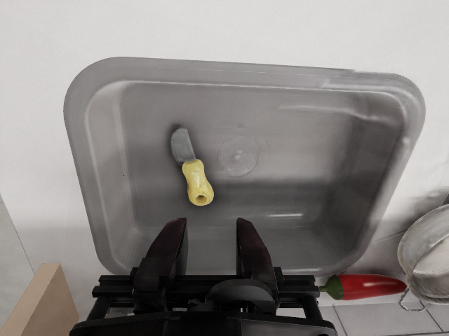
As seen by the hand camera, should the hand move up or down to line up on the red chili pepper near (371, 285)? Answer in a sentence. In the gripper's camera frame, the direction toward the red chili pepper near (371, 285) is down.
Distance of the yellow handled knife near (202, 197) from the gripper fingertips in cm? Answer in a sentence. From the fingertips, the distance to the yellow handled knife near (202, 197) comes to 7.8 centimeters.
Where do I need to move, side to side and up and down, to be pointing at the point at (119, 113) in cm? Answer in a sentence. In the plane normal to the approach direction, the tool must move to align with the point at (119, 113) by 7.0 centimeters left and 6.0 centimeters up.
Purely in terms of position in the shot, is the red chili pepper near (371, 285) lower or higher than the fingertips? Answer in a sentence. In the shot, the red chili pepper near (371, 285) appears lower than the fingertips.
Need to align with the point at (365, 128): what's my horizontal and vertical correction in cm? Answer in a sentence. Centering the claw on the point at (365, 128) means moving it 12.2 centimeters right and 4.6 centimeters up.
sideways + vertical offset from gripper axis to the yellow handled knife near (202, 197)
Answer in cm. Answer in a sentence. The sideways and vertical offset from the gripper's axis to the yellow handled knife near (202, 197) is 1.2 centimeters left and 1.7 centimeters down.
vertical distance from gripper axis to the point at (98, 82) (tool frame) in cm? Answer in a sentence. Measured in the wrist cam image, the point at (98, 82)'s vertical distance from the end effector's aim line is 8.5 centimeters up.
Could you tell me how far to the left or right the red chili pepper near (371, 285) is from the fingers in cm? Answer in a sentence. Seen from the wrist camera, the red chili pepper near (371, 285) is offset from the fingertips by 13.9 centimeters right.
